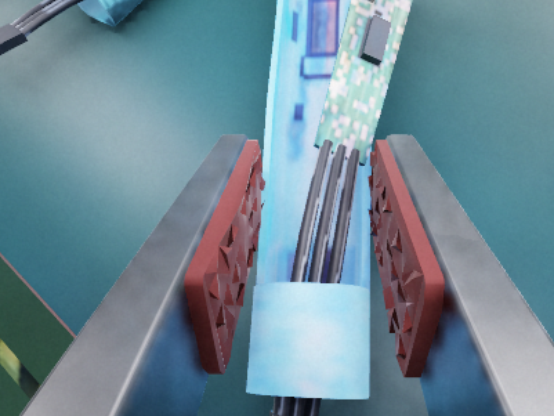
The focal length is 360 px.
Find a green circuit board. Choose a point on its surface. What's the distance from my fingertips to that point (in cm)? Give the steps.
Where the fingertips would meet: at (316, 176), depth ≈ 7.5 cm
Green circuit board: at (386, 4), depth ≈ 8.6 cm
Ahead = object depth - fingertip depth = 8.6 - 7.5 = 1.1 cm
Right of the fingertips ≈ 1.7 cm
Down from the fingertips ≈ -4.2 cm
Straight-line distance = sqrt(ahead^2 + right^2 + down^2) = sqrt(1.1^2 + 1.7^2 + (-4.2)^2) = 4.7 cm
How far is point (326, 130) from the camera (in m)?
0.073
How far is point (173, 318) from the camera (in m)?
0.035
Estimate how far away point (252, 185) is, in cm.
6.1
